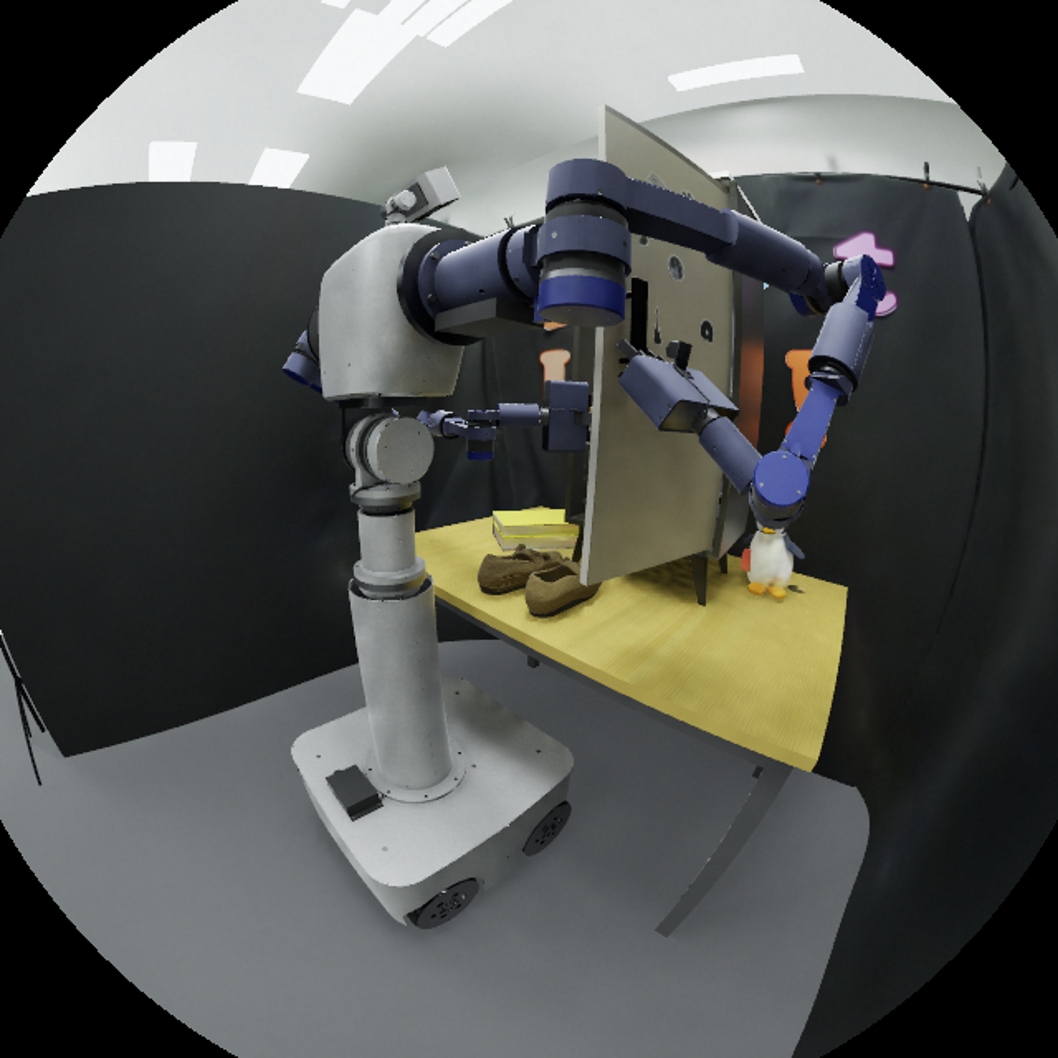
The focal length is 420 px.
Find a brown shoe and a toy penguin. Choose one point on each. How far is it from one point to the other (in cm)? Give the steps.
Brown shoe: pixel (554, 586), depth ≈ 78.4 cm
Toy penguin: pixel (762, 562), depth ≈ 91.4 cm
Gap across the image ≈ 52.9 cm
Depth gap = 91.4 - 78.4 = 13.0 cm
Straight-line distance = √(gap across the image² + depth gap²) = √(52.9² + 13.0²) = 54.5 cm
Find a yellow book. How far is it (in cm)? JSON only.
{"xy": [511, 526], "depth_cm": 116.3}
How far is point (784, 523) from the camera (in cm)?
35.6
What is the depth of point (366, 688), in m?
0.740
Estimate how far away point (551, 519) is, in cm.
123.5
